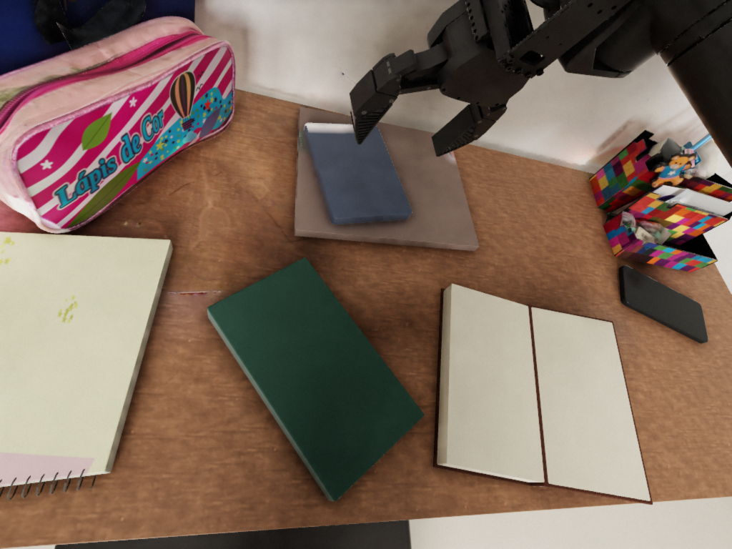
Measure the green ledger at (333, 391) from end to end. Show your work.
Real size ≈ 19.4 cm
Opposite edges: (258, 280), (378, 459)
Size in pixels = √((378 - 258)² + (459 - 280)²) = 216 px
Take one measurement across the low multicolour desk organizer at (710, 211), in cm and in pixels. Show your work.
Real size ≈ 12.7 cm
Opposite edges: (658, 265), (674, 185)
Size in pixels = √((674 - 658)² + (265 - 185)²) = 82 px
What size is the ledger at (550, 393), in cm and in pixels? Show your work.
Real size ≈ 21.9 cm
Opposite edges: (436, 376), (631, 406)
Size in pixels = √((631 - 436)² + (406 - 376)²) = 197 px
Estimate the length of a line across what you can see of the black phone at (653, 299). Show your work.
Real size ≈ 14.8 cm
Opposite edges: (619, 282), (705, 326)
Size in pixels = √((705 - 619)² + (326 - 282)²) = 97 px
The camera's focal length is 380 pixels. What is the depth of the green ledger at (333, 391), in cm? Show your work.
Distance = focal length × real size / size in pixels = 380 × 19.4 / 216 = 34.1 cm
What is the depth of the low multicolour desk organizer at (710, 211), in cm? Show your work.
Distance = focal length × real size / size in pixels = 380 × 12.7 / 82 = 58.9 cm
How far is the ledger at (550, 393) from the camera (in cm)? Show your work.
Distance = focal length × real size / size in pixels = 380 × 21.9 / 197 = 42.2 cm
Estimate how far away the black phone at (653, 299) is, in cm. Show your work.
Distance = focal length × real size / size in pixels = 380 × 14.8 / 97 = 58.0 cm
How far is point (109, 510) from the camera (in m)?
0.272
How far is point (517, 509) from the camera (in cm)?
36.2
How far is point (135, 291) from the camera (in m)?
0.330
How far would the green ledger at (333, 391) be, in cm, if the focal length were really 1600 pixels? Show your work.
Distance = focal length × real size / size in pixels = 1600 × 19.4 / 216 = 143.7 cm
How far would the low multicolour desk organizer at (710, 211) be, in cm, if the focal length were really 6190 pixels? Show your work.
Distance = focal length × real size / size in pixels = 6190 × 12.7 / 82 = 958.7 cm
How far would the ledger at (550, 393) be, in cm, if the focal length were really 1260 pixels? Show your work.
Distance = focal length × real size / size in pixels = 1260 × 21.9 / 197 = 140.1 cm
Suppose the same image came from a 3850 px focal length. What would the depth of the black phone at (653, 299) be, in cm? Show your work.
Distance = focal length × real size / size in pixels = 3850 × 14.8 / 97 = 587.4 cm
